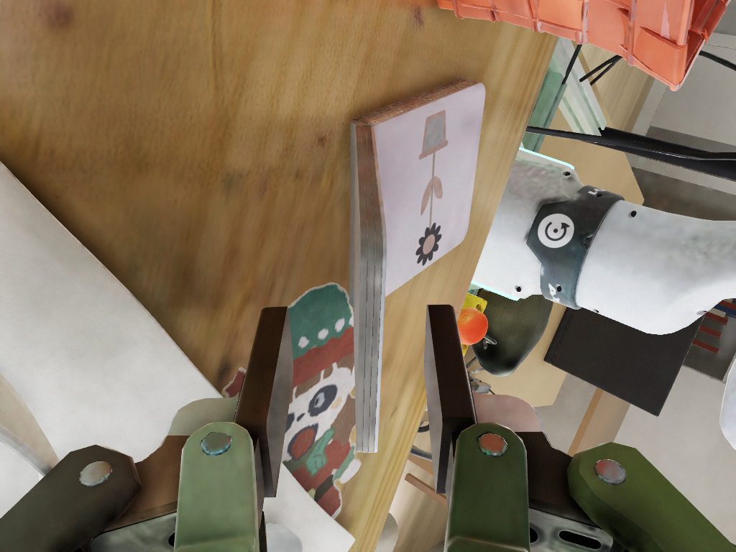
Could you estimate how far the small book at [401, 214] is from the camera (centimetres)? 22.0cm.
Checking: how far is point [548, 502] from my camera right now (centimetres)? 10.0cm.
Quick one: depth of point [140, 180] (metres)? 0.140m.
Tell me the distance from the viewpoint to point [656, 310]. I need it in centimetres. 52.8cm.
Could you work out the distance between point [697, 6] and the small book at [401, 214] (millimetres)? 109mm.
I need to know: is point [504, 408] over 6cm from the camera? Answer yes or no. Yes.
